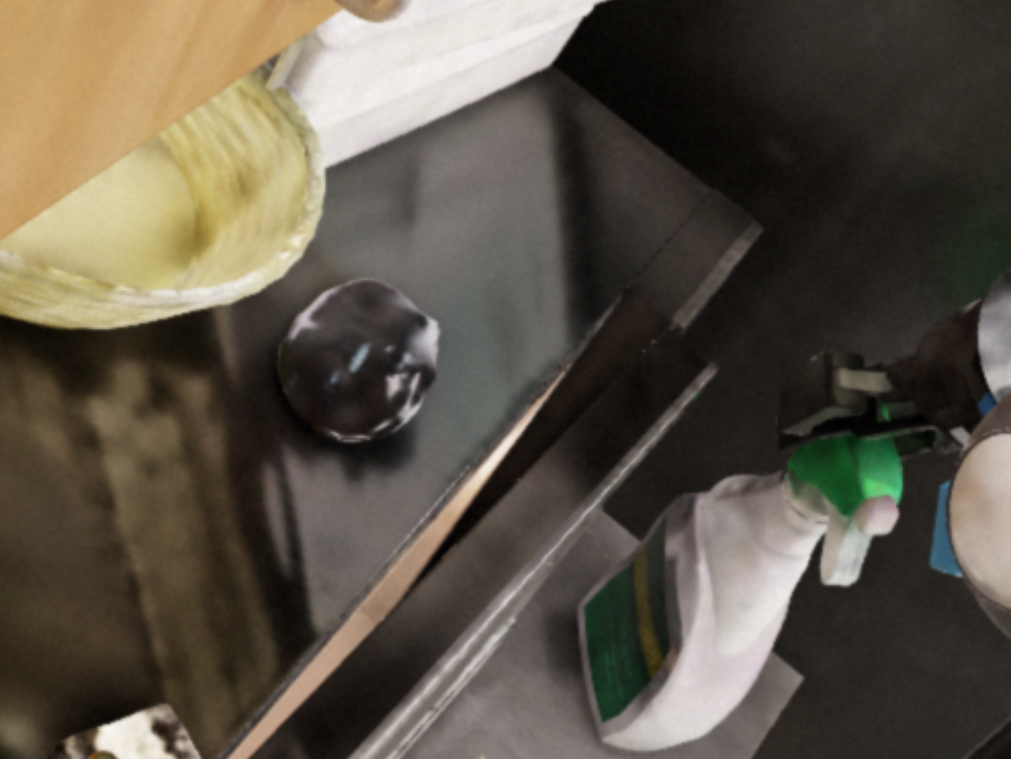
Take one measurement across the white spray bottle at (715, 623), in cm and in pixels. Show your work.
Real size ≈ 10.0 cm
Endpoints: (635, 550), (762, 666)
Size in the image = √((762 − 635)² + (666 − 550)²) = 172 px
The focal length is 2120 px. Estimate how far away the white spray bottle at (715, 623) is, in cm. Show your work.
Distance = focal length × real size ÷ size in the image = 2120 × 10.0 ÷ 172 = 123.3 cm
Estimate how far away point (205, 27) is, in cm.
60.2
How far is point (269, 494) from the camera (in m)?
0.809
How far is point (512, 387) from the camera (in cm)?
90.3
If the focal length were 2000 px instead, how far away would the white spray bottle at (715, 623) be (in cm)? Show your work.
Distance = focal length × real size ÷ size in the image = 2000 × 10.0 ÷ 172 = 116.3 cm
